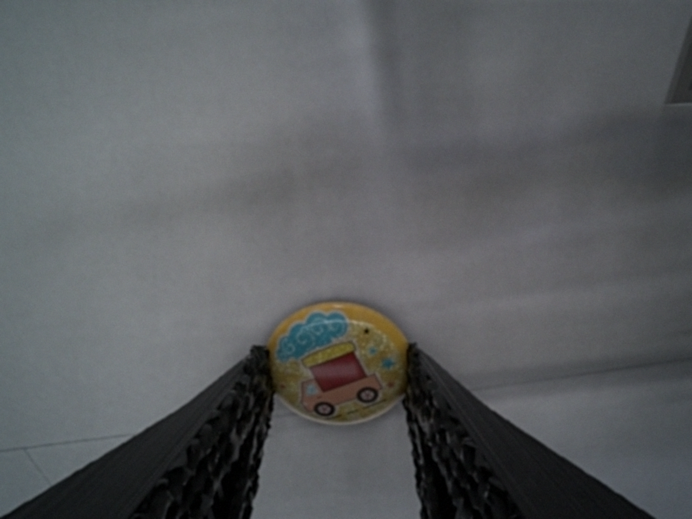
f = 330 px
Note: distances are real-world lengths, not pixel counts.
point (215,450) ↔ point (422,371) distance: 2 in
range point (198,453) to the round yellow cartoon badge near (359,363): 2 in
the round yellow cartoon badge near (359,363) distance from lens: 4 in
point (468,433) vs point (297,383) farther: Point (297,383)
point (257,386) distance from viewpoint: 3 in
more remote of point (198,453) and point (327,331): Point (327,331)
point (468,433) ↔ point (297,383) distance: 2 in
point (422,371) distance to camera: 3 in
